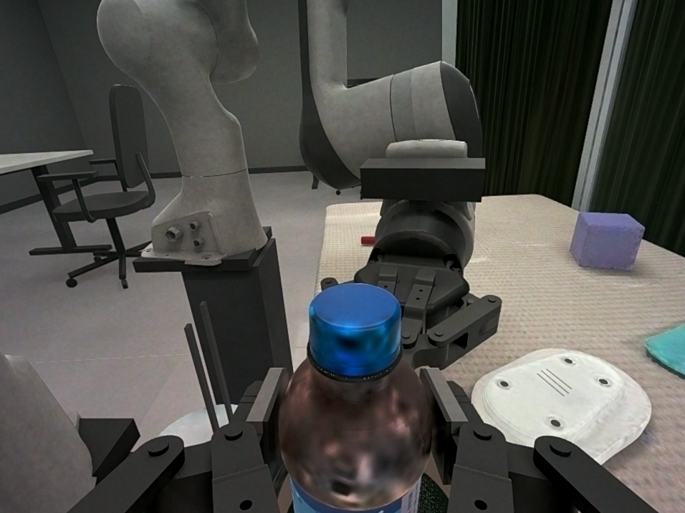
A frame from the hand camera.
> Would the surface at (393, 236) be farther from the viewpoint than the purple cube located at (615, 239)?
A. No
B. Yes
A. No
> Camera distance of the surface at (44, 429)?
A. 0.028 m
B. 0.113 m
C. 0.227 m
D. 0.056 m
C. 0.227 m
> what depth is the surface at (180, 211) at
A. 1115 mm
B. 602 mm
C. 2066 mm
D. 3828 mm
B. 602 mm
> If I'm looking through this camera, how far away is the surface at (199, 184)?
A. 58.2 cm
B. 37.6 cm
A. 58.2 cm
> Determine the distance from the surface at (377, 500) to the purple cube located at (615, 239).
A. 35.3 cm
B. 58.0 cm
B. 58.0 cm
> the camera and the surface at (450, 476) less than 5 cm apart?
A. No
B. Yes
A. No
